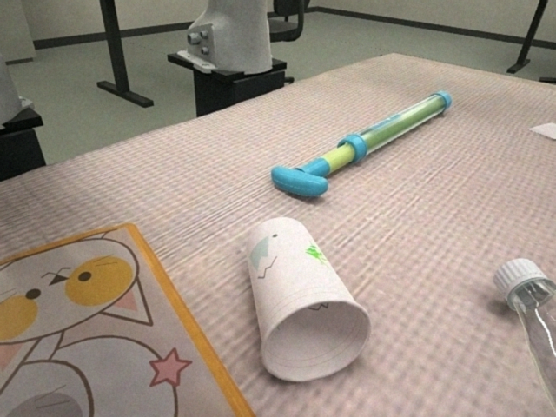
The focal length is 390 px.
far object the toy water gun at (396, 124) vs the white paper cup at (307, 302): the toy water gun
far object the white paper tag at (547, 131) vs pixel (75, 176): the white paper tag at (547, 131)
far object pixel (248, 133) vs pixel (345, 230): pixel (248, 133)
